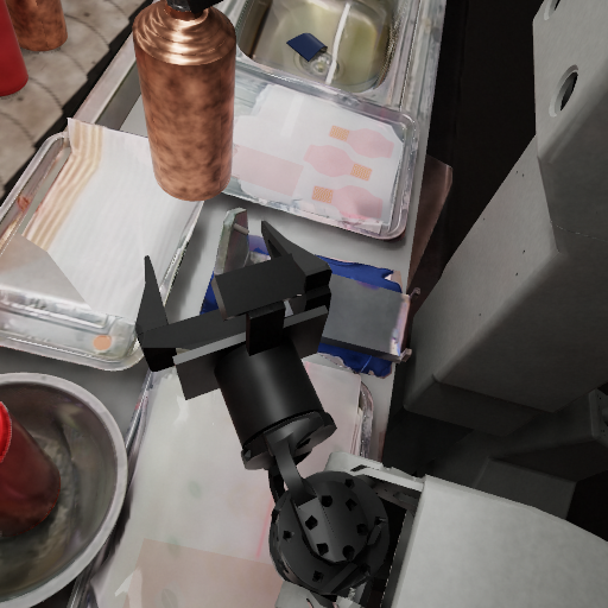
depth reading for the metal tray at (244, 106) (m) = 0.839
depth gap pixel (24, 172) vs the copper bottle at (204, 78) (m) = 0.221
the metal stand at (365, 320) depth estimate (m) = 0.661
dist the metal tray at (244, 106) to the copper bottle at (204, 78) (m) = 0.453
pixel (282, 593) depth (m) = 0.287
